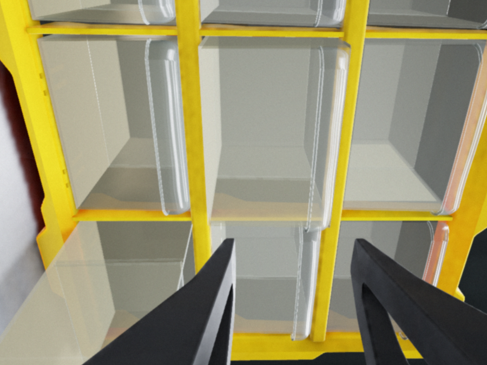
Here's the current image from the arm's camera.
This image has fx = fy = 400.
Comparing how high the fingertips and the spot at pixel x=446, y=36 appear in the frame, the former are lower.
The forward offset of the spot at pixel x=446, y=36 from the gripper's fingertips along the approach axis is 13.8 cm.
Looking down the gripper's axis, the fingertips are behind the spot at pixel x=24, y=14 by 13.5 cm.
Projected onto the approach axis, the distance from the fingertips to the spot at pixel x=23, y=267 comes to 9.3 cm.
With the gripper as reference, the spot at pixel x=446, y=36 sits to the right.
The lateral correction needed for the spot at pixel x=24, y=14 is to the left.
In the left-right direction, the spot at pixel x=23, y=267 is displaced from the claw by 16.5 cm to the left.
